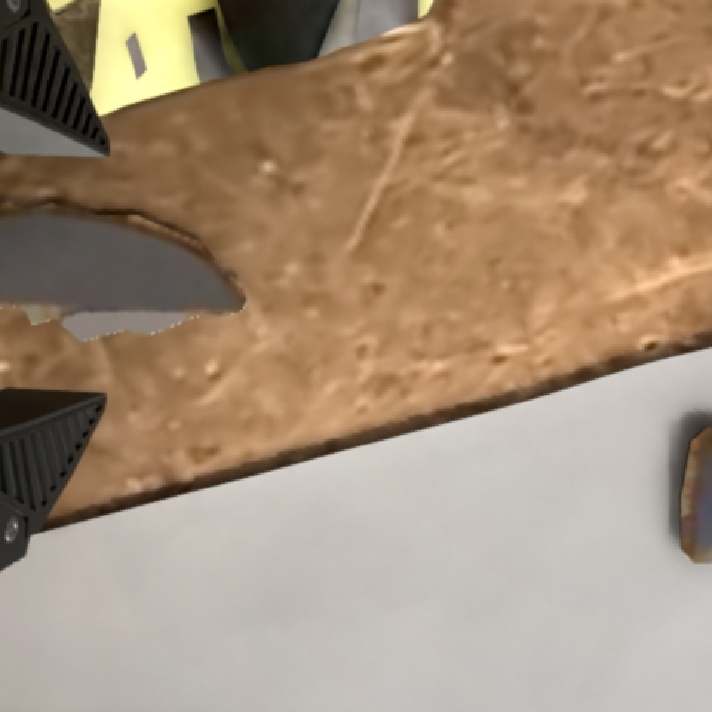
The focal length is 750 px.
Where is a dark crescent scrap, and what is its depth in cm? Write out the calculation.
Pixel: (147, 288)
Edge pixels: (56, 321), (72, 207)
Size in pixels = √((72 - 56)² + (321 - 207)²) = 115 px
Real size ≈ 3.4 cm
Depth = focal length × real size / size in pixels = 750 × 3.4 / 115 = 22.2 cm
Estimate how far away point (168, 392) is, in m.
0.230
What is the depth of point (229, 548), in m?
0.233
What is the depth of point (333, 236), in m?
0.227
